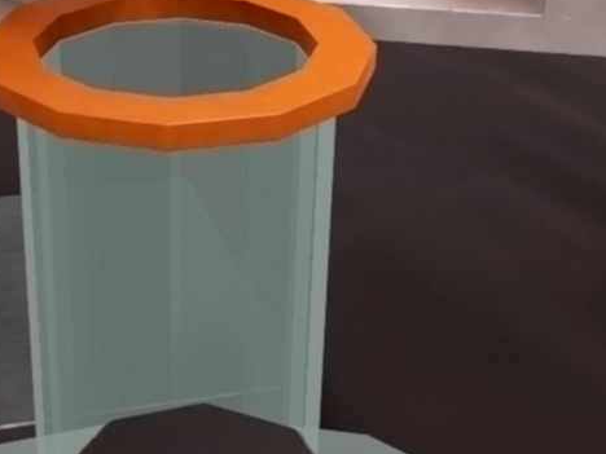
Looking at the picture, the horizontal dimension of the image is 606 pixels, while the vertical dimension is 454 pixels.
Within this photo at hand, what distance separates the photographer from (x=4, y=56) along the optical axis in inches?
8.09

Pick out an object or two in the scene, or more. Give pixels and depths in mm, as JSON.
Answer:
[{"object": "transparent tube", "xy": [166, 241], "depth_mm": 201}]

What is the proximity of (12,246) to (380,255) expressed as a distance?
0.099m

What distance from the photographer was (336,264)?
14.84 inches

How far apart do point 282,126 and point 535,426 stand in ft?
0.483

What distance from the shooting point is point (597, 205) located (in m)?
0.412

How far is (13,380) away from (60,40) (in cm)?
8.8

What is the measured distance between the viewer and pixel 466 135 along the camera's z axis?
17.71 inches

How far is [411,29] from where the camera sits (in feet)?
0.809

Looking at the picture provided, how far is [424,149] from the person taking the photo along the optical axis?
440 mm

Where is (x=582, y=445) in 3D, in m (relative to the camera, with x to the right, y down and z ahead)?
(0.058, 0.046, 0.313)

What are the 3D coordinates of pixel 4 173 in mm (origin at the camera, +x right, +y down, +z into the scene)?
(-85, -15, 416)

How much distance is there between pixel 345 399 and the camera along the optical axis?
12.77 inches

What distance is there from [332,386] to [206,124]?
149mm

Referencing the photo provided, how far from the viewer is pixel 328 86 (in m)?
0.200
